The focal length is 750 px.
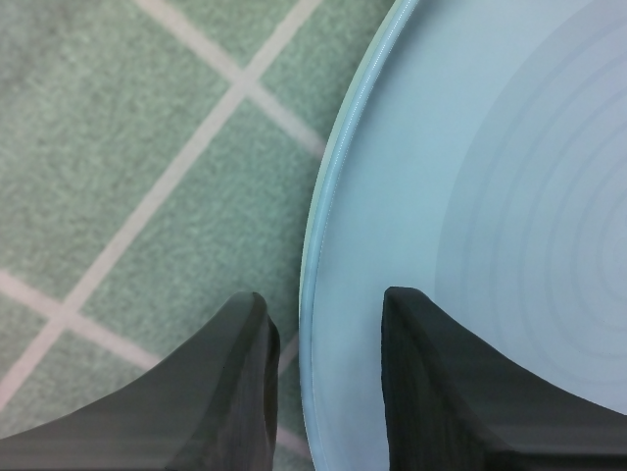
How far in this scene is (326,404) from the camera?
14.1cm

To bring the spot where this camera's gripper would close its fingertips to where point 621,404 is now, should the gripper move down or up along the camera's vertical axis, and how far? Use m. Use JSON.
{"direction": "down", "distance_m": 0.021}

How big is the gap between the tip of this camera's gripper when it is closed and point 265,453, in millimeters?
24

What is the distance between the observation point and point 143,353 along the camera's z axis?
0.422 ft

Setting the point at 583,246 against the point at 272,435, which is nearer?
the point at 272,435

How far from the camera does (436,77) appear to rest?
131mm

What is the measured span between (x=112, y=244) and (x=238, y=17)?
4.1cm

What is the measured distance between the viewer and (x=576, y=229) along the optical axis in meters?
0.156

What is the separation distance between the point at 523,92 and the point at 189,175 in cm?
6.4

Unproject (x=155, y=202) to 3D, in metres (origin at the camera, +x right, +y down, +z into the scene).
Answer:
(-0.026, -0.005, 0.121)

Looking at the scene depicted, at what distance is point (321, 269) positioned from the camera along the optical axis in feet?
0.434

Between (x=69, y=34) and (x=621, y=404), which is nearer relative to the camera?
(x=69, y=34)

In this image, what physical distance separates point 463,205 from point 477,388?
0.070m

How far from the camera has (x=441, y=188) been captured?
5.47 inches

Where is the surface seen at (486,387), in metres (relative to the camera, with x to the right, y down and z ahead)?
(0.018, 0.015, 0.077)

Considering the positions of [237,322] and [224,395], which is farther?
[237,322]

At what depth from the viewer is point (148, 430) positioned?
6.5 cm

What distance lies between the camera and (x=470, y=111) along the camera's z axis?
136 millimetres

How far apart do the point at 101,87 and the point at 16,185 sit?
0.019m

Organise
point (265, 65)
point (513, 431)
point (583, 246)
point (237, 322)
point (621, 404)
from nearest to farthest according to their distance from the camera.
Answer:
point (513, 431)
point (237, 322)
point (265, 65)
point (583, 246)
point (621, 404)

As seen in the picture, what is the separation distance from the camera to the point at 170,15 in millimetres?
113

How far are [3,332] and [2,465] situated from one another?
0.229ft

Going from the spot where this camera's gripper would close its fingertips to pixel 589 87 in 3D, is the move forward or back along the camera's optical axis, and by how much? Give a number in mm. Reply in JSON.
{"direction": "forward", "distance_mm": 21}

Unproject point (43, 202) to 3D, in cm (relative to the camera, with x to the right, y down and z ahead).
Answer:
(-4.1, -0.5, 11.4)

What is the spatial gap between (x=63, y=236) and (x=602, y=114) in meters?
0.104

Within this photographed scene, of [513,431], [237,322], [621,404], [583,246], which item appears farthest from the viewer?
[621,404]

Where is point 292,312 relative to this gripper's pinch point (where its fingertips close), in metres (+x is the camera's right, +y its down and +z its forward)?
(-0.006, -0.005, 0.014)
